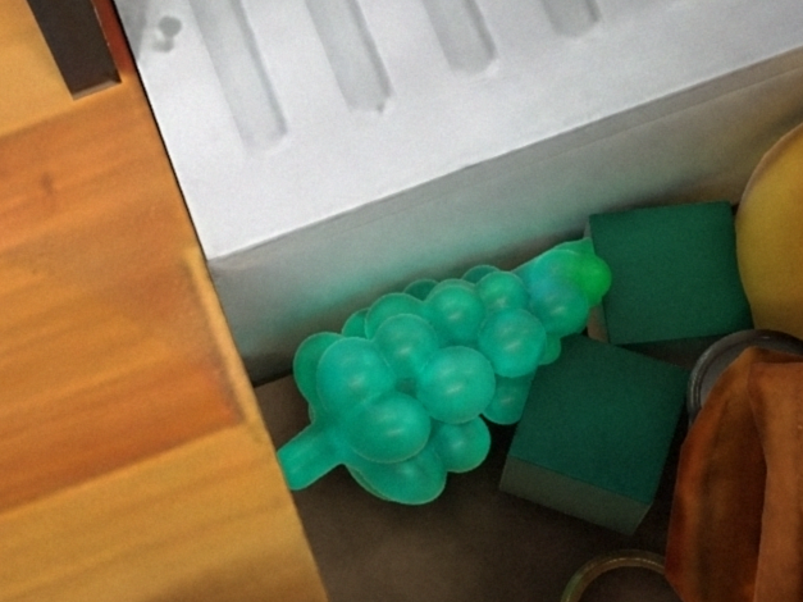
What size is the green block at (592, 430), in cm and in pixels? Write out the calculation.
Real span ≈ 2.9 cm
Endpoints: (524, 407), (667, 455)
Span in pixels = sqrt((667 - 524)^2 + (455 - 407)^2) = 151 px
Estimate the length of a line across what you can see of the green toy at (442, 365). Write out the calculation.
Real span ≈ 3.6 cm
Endpoints: (402, 292), (488, 449)
Span in pixels = sqrt((488 - 402)^2 + (449 - 292)^2) = 179 px
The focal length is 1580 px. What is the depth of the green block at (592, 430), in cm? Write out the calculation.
Depth = focal length * real span / span in pixels = 1580 * 2.9 / 151 = 30.3 cm
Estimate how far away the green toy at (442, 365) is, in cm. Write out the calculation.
Depth = focal length * real span / span in pixels = 1580 * 3.6 / 179 = 31.8 cm
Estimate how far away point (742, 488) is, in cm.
29.0
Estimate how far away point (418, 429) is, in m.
0.303
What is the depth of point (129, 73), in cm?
26.5
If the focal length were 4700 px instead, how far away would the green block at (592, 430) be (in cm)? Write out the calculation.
Depth = focal length * real span / span in pixels = 4700 * 2.9 / 151 = 90.3 cm
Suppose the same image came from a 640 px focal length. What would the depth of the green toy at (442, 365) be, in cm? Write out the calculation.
Depth = focal length * real span / span in pixels = 640 * 3.6 / 179 = 12.9 cm
